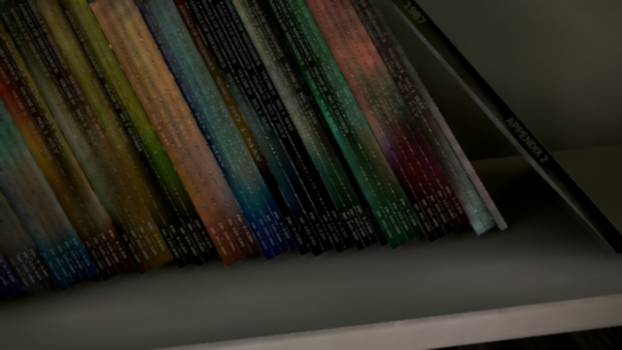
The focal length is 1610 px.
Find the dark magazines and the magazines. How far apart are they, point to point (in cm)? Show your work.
Dark magazines: at (204, 17), depth ≈ 116.2 cm
Magazines: at (53, 78), depth ≈ 116.1 cm
Offset across the image ≈ 11.7 cm
Depth offset = 116.2 − 116.1 = 0.1 cm
Total distance = √(offset across the image² + depth offset²) = √(11.7² + 0.1²) = 11.7 cm
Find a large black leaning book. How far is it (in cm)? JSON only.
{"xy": [514, 133], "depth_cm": 116.0}
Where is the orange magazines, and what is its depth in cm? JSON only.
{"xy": [135, 60], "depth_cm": 116.4}
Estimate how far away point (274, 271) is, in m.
1.22
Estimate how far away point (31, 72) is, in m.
1.16
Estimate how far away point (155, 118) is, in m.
1.18
